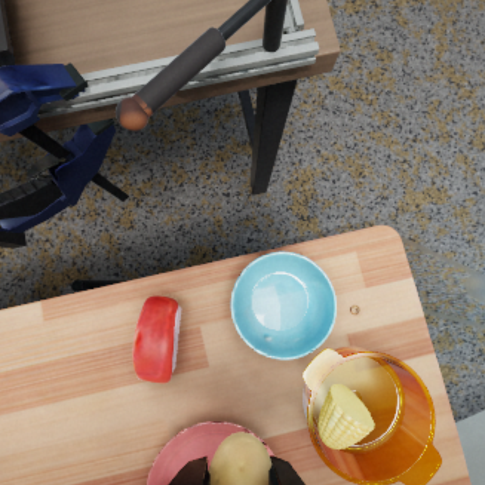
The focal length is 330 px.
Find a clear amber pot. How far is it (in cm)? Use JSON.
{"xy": [405, 401], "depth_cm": 23.5}
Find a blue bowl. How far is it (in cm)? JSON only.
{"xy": [300, 318], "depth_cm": 24.5}
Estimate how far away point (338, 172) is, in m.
0.808
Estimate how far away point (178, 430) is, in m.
0.240
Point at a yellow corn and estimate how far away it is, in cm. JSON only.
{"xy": [341, 405], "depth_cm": 21.2}
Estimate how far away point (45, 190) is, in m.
0.318
